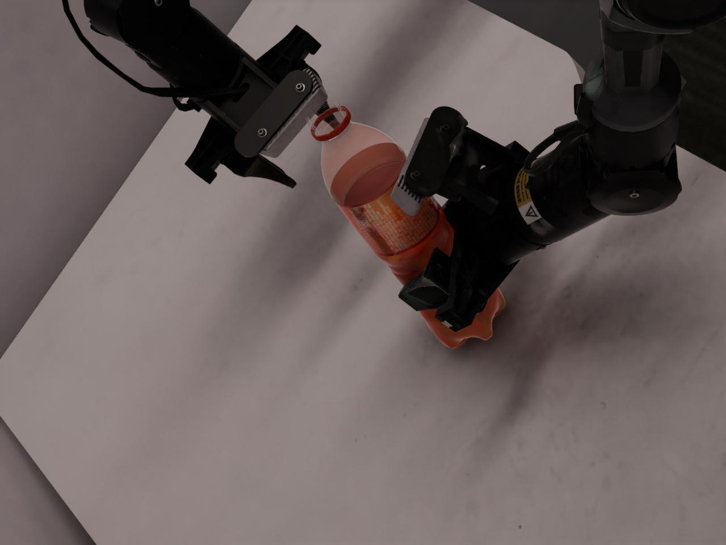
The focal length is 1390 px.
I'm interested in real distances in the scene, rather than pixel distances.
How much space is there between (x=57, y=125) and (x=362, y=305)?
1.374ft

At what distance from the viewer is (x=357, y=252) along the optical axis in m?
1.231

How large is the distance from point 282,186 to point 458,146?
1.284ft

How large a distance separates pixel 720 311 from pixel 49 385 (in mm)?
714

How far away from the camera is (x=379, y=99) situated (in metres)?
1.286

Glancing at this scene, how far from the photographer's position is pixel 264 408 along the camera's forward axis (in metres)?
1.227

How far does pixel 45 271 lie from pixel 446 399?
56.3 cm

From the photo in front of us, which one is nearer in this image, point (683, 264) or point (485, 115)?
point (683, 264)

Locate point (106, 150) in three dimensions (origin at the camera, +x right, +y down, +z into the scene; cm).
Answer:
(-27.0, -12.9, 146.9)

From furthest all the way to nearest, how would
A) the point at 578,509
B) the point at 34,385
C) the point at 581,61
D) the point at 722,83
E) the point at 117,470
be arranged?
the point at 722,83 → the point at 581,61 → the point at 34,385 → the point at 117,470 → the point at 578,509

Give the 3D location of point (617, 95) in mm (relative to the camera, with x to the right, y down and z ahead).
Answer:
(147, -102, 800)

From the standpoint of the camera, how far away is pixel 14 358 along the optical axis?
1.464 m

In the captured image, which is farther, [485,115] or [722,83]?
[722,83]

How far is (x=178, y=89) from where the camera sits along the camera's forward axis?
106.6 centimetres

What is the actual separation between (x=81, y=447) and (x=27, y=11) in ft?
1.393

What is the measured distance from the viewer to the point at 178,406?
1292mm

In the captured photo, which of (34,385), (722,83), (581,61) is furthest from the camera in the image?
(722,83)

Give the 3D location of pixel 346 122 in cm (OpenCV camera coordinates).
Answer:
(-1.2, -10.4, 97.1)

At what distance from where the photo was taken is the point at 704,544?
37.12 inches

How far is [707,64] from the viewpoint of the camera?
6.553 ft

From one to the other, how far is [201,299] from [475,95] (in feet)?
1.081

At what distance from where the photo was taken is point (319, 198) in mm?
1285

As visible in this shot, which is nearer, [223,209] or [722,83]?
[223,209]
